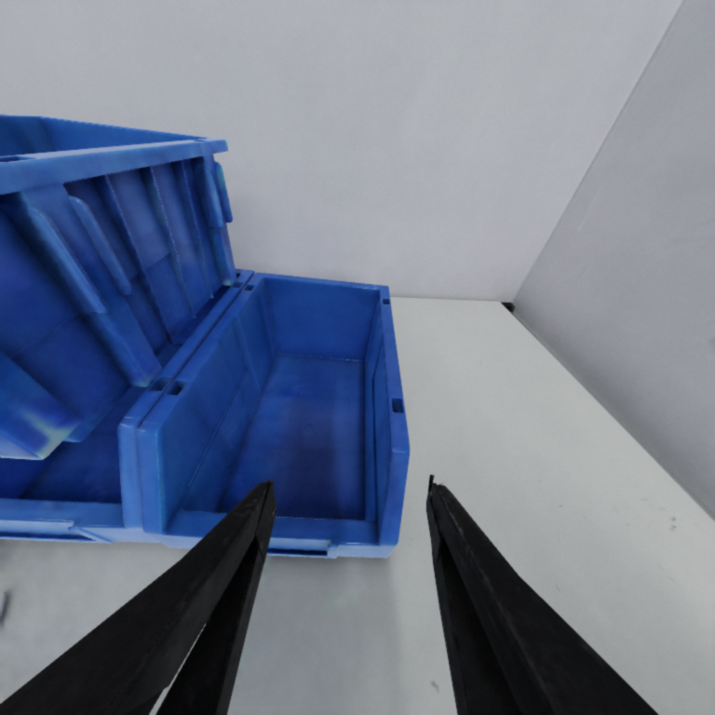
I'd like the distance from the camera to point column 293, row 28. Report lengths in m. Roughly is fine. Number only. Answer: 0.29
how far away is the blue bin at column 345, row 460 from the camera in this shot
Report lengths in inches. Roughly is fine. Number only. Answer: 10
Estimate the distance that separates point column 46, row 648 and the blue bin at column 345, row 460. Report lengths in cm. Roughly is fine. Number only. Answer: 21
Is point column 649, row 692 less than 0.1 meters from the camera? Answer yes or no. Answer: No.
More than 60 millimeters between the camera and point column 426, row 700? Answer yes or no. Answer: Yes.
